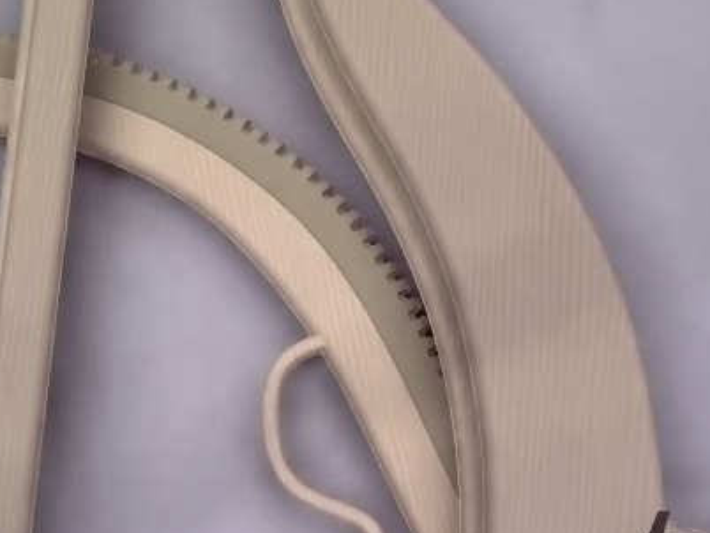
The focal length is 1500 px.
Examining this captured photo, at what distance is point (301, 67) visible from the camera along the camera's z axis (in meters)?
0.18

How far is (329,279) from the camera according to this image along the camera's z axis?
0.558 ft

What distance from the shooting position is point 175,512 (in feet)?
0.55

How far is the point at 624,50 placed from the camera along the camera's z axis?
183mm

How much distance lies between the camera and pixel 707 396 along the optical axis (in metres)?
0.17

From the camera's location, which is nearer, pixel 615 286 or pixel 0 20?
pixel 615 286

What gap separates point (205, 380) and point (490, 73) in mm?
47

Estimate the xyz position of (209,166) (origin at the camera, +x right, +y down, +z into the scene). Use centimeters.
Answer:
(-1.7, -1.1, 17.2)

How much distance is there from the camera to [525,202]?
6.36 inches

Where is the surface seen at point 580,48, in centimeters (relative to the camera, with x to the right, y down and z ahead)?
(2.7, -2.6, 18.3)

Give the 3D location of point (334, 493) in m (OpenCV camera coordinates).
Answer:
(-0.002, 0.026, 0.170)

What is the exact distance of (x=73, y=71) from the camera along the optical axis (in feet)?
0.54

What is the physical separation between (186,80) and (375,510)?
5.6 centimetres

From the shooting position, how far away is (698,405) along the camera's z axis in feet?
0.57

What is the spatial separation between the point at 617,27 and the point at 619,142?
1.4 cm

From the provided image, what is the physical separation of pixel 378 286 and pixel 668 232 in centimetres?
3.6

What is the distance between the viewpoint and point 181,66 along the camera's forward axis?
181 mm

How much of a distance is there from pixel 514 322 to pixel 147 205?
47 mm
